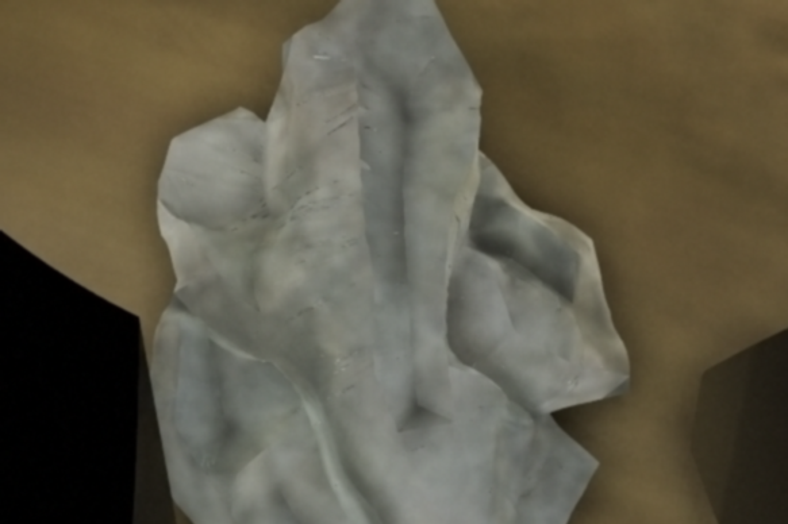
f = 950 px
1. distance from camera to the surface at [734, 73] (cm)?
14.1cm
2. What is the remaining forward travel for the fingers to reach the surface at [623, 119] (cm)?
4.1cm
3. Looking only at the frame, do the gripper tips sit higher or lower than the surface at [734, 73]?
lower
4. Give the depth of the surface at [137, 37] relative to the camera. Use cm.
14.0cm
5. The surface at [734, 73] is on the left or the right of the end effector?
right
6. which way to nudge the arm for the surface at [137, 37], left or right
left
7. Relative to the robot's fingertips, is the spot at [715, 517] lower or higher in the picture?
lower
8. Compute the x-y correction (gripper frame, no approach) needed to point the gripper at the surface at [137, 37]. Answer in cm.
left 3.9cm / up 3.3cm
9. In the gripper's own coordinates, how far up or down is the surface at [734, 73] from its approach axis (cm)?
up 2.8cm
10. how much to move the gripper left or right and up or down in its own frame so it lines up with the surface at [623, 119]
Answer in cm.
right 3.2cm / up 2.2cm
